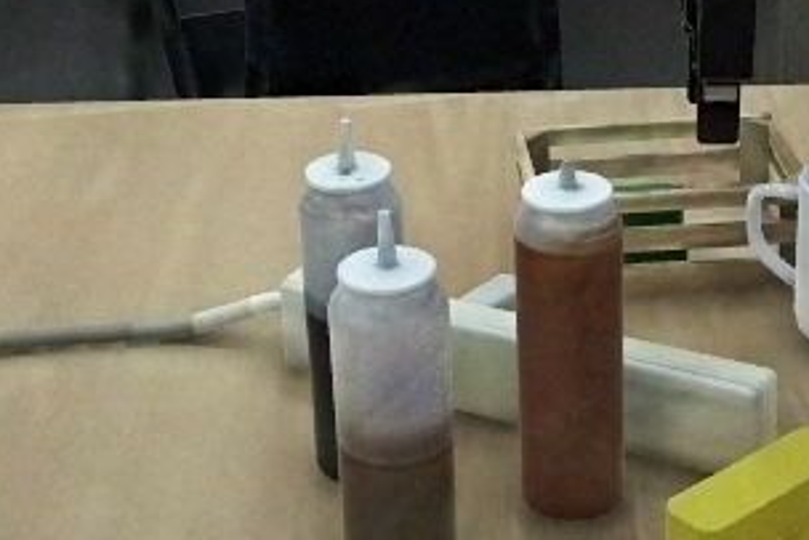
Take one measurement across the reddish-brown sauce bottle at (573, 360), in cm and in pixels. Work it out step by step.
Real span: about 4.7 cm
Edges: (516, 361), (622, 360)
Apparent span = sqrt((622 - 516)^2 + (361 - 360)^2) = 106 px
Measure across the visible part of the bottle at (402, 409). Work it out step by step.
Real span: about 4.7 cm
Edges: (335, 414), (452, 407)
Apparent span = sqrt((452 - 335)^2 + (414 - 407)^2) = 117 px
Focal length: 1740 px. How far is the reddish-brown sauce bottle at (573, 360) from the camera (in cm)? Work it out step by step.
Distance from the camera = focal length * real span / apparent span = 1740 * 4.7 / 106 = 77.2 cm
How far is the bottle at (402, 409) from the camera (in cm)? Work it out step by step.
Distance from the camera = focal length * real span / apparent span = 1740 * 4.7 / 117 = 69.9 cm
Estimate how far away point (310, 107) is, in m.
1.277
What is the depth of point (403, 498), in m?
0.701
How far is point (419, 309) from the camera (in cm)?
68.0
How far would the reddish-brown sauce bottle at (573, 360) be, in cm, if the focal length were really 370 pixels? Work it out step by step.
Distance from the camera = focal length * real span / apparent span = 370 * 4.7 / 106 = 16.4 cm
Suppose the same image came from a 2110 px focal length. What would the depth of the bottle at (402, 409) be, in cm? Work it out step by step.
Distance from the camera = focal length * real span / apparent span = 2110 * 4.7 / 117 = 84.8 cm
